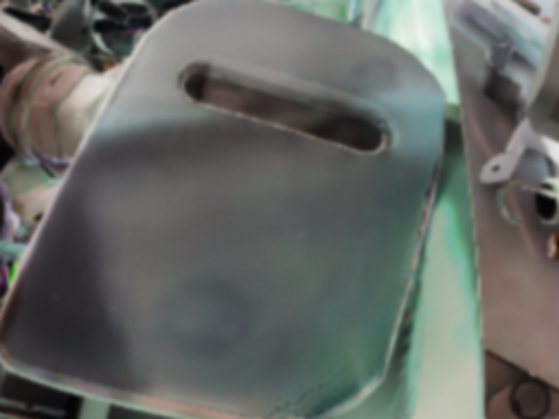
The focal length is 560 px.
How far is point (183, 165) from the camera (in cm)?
9.9
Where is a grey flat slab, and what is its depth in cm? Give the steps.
Location: (272, 216)
Edge pixels: (68, 167), (414, 266)
Size in the image = √((414 − 68)² + (266 − 167)²) = 360 px
Physical size ≈ 6.6 cm
Depth = focal length × physical size / size in the image = 560 × 6.6 / 360 = 10.3 cm
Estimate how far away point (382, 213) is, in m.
0.104
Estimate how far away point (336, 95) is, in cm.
11.2
